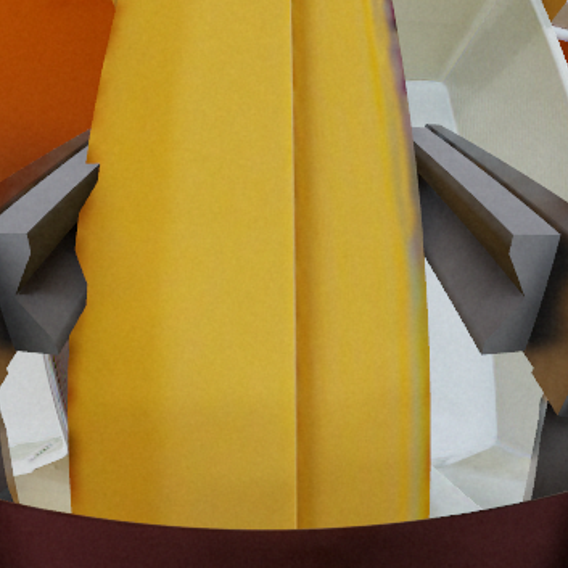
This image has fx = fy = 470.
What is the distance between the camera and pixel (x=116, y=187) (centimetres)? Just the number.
7.6
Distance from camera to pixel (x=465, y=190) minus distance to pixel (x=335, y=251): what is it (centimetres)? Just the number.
-2.1
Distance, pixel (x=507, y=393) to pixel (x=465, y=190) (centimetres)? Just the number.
27.8
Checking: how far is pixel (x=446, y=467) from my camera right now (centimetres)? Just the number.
30.2
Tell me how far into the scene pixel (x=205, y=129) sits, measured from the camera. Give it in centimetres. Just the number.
7.9
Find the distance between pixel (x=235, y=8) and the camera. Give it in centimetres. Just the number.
8.3
